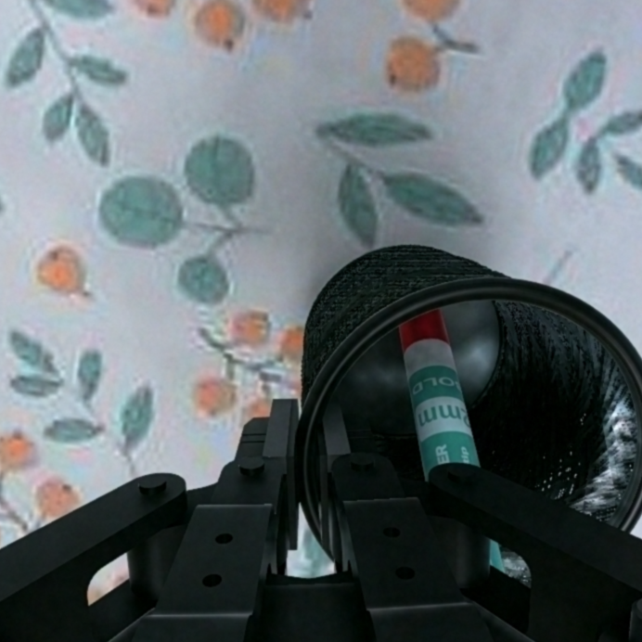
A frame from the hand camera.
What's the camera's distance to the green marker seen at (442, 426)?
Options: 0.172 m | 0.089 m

0.172 m

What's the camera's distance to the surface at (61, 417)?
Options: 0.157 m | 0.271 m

0.271 m

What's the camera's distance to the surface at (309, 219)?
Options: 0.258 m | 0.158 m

0.258 m

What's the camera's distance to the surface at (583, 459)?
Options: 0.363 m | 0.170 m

0.170 m

